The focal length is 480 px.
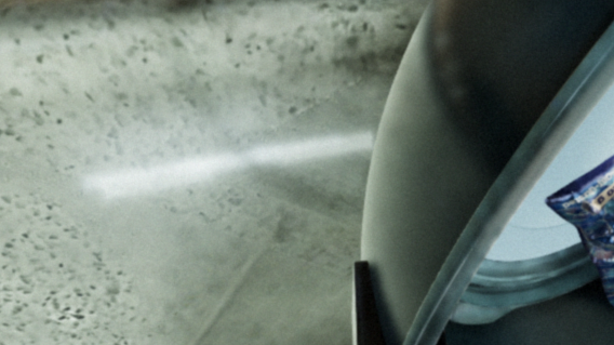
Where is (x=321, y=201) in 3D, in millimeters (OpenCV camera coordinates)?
(8, 15, 240)

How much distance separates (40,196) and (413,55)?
16.9 centimetres

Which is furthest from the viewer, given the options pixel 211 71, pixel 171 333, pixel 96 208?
pixel 171 333

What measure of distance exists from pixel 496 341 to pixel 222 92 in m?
0.17

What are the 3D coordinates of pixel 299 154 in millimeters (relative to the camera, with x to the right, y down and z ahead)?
(-3, -8, 220)

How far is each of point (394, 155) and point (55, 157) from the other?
152mm

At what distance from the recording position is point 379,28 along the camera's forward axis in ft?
0.64

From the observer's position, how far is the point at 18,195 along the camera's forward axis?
7.86 inches

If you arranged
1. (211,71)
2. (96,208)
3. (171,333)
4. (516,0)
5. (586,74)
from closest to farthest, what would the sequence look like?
(586,74)
(516,0)
(211,71)
(96,208)
(171,333)

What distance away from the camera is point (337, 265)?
0.889ft

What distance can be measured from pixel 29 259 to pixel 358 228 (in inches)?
6.14

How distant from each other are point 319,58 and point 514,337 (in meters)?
0.17

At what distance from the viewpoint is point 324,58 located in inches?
7.71

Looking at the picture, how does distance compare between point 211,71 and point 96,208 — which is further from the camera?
point 96,208

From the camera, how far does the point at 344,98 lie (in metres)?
0.21

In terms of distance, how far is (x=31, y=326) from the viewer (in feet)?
0.79

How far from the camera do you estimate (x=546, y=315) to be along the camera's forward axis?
240 mm

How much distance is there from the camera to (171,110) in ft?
0.64

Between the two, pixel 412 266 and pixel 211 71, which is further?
pixel 211 71

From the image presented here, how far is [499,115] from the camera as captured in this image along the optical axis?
2.47 inches

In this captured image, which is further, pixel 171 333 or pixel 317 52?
pixel 171 333

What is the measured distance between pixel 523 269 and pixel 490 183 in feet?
0.62

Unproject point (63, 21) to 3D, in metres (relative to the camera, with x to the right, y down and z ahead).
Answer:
(-0.084, -0.052, 0.171)
